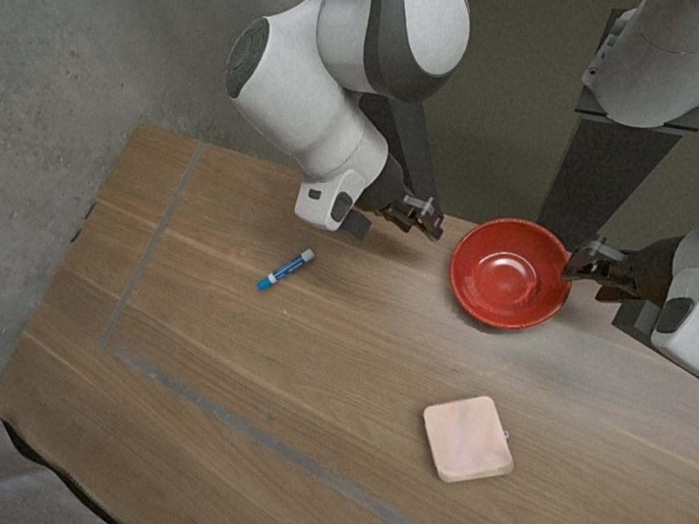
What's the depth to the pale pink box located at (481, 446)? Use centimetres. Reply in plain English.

I'd estimate 54.4 centimetres.

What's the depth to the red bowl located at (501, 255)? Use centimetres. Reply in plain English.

I'd estimate 65.0 centimetres.

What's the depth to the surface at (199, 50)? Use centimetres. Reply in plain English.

I'd estimate 105.5 centimetres.

